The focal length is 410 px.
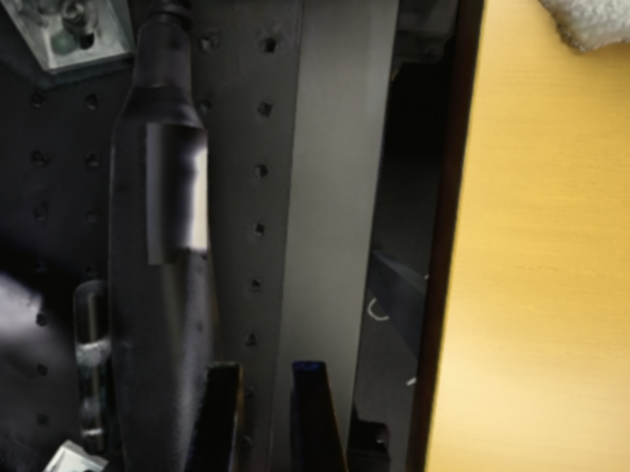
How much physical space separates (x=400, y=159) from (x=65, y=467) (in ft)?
2.790

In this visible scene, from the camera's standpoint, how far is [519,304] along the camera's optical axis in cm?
20.5

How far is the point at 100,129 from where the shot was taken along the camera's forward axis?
178mm

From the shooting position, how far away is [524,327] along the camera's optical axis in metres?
0.206

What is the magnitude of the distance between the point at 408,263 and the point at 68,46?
0.845 metres

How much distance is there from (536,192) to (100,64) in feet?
0.663

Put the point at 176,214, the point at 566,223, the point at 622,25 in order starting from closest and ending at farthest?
1. the point at 176,214
2. the point at 622,25
3. the point at 566,223

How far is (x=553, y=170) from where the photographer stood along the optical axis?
20.2cm

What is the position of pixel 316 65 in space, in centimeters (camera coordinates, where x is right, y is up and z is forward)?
(0.0, 7.4, 19.0)

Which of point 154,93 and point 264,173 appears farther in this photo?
point 264,173

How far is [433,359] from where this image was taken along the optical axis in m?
0.215

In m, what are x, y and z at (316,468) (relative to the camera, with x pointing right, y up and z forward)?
(0.000, -0.035, 0.060)

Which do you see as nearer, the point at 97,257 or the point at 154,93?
the point at 154,93

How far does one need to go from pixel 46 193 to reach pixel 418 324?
38.9 cm

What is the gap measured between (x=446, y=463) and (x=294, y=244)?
0.136 m

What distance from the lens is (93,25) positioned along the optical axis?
167 mm

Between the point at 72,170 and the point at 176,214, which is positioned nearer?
the point at 176,214

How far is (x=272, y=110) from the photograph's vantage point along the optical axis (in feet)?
0.586

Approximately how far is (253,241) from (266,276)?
0.66 inches

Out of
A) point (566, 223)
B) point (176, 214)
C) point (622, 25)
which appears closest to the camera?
point (176, 214)

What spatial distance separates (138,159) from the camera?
5.57 inches

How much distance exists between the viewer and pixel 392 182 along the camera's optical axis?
36.74 inches

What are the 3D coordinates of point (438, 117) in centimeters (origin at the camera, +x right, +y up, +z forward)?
(25.4, 24.4, 92.6)
